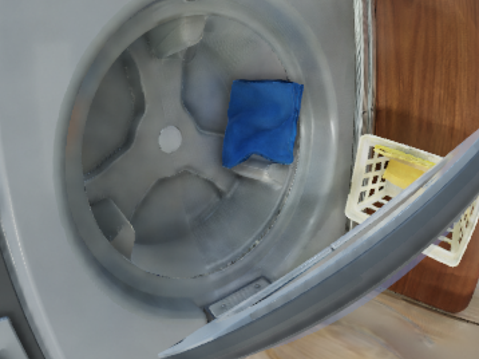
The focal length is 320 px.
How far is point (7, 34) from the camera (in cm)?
11.9
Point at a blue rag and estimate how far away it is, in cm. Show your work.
Location: (252, 123)
Opposite edges: (258, 155), (268, 79)
Apparent size = √((268 − 258)² + (155 − 79)²) = 77 px
Physical size ≈ 8.2 cm
Depth = focal length × physical size ÷ apparent size = 320 × 8.2 ÷ 77 = 34.1 cm
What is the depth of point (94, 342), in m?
0.172
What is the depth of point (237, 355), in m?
0.080
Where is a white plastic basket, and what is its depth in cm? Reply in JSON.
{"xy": [394, 190], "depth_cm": 36.1}
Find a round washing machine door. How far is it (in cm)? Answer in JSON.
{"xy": [436, 212], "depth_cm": 6.7}
